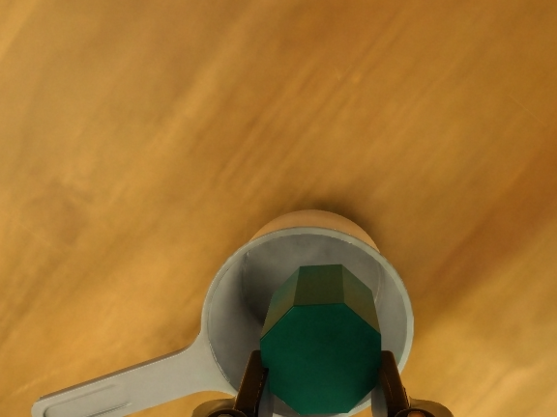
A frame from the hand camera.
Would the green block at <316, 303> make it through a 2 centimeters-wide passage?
No.
